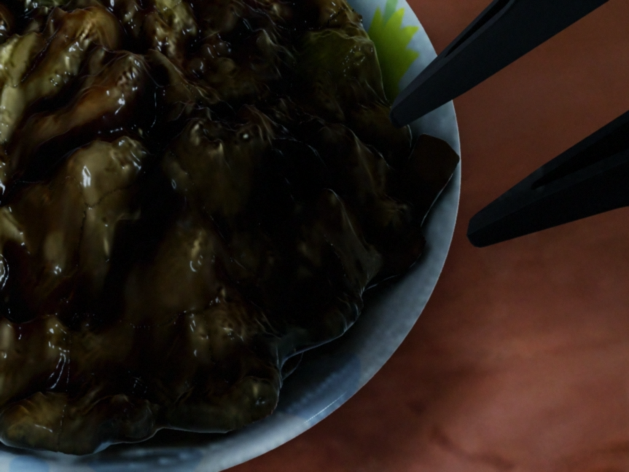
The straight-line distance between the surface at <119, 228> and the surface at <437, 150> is 8.2 cm.
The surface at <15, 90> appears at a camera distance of 55.4 cm.
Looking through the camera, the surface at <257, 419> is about 52.0 cm away.
